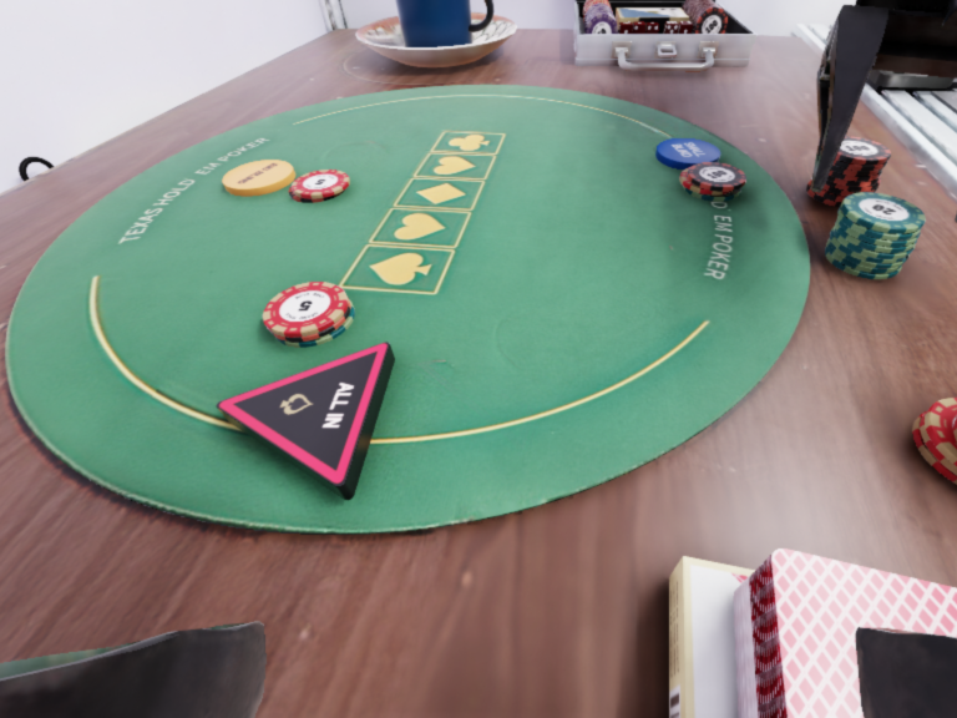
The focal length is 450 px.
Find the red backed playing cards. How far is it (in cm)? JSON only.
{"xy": [743, 678], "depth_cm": 10.9}
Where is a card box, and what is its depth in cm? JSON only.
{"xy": [693, 672], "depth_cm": 11.4}
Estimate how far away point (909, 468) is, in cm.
17.4
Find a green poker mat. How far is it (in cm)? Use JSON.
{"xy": [161, 294], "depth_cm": 24.6}
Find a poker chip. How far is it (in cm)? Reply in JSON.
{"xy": [866, 147], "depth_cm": 30.0}
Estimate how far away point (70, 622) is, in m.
0.139
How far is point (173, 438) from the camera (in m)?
0.182
